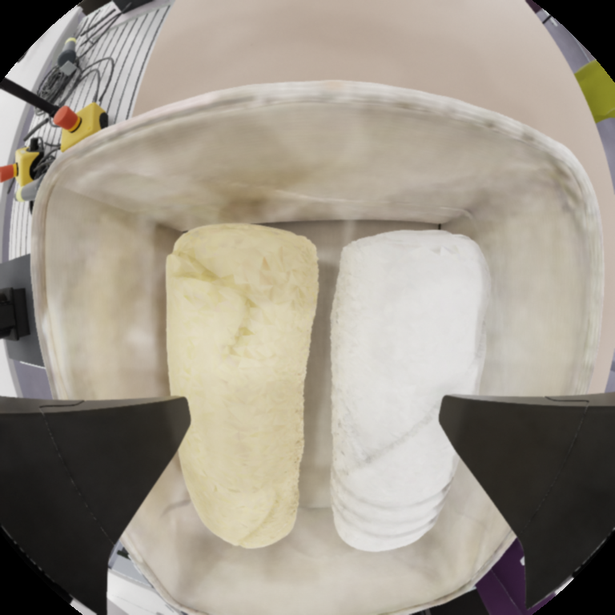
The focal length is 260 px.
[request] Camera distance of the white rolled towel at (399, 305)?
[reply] Roughly 10.3 cm.
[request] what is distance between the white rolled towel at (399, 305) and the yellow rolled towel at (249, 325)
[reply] Close to 6.1 cm.
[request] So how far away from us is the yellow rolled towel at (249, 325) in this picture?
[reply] It's roughly 10.3 cm from the lens.
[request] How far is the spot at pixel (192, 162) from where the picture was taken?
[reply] Somewhere near 8.3 cm.
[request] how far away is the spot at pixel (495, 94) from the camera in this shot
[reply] The depth is 15.6 cm.
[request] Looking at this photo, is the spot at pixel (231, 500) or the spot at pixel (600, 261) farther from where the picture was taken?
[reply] It's the spot at pixel (231, 500).
